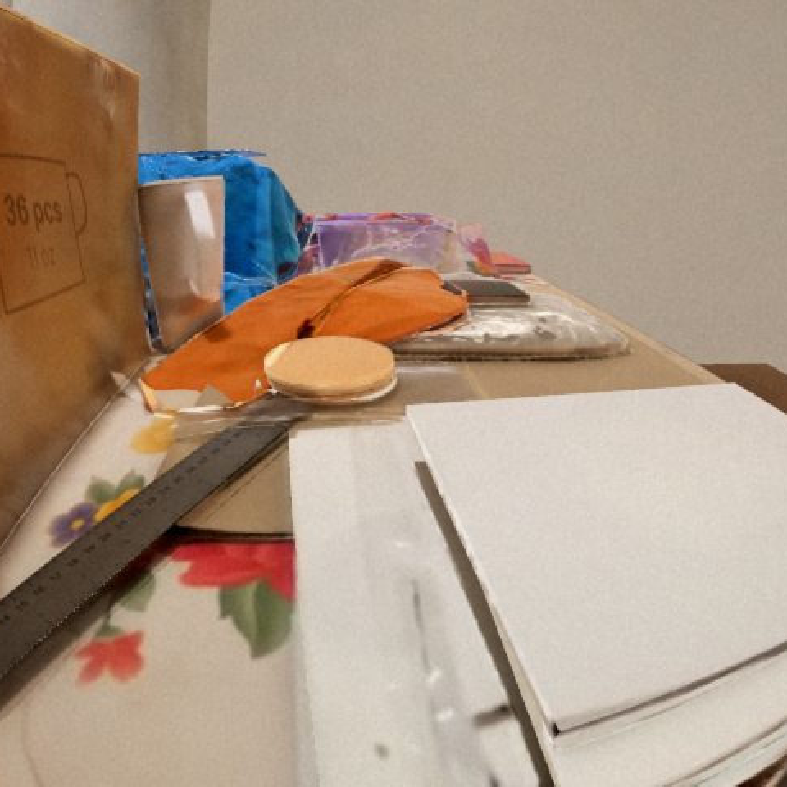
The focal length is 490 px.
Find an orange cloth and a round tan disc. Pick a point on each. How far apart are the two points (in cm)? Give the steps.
Orange cloth: pixel (351, 304), depth: about 43.6 cm
Round tan disc: pixel (335, 356), depth: about 34.0 cm
Gap in the image plane: about 5.5 cm
Depth gap = 43.6 - 34.0 = 9.6 cm
Total distance = sqrt(gap in the image plane^2 + depth gap^2) = sqrt(5.5^2 + 9.6^2) = 11.1 cm
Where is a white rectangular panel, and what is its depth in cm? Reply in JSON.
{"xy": [709, 730], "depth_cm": 8.0}
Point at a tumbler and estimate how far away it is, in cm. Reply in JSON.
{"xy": [164, 217], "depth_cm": 36.2}
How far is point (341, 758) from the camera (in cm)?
9.9
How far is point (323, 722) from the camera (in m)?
0.109
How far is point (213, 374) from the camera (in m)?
0.362
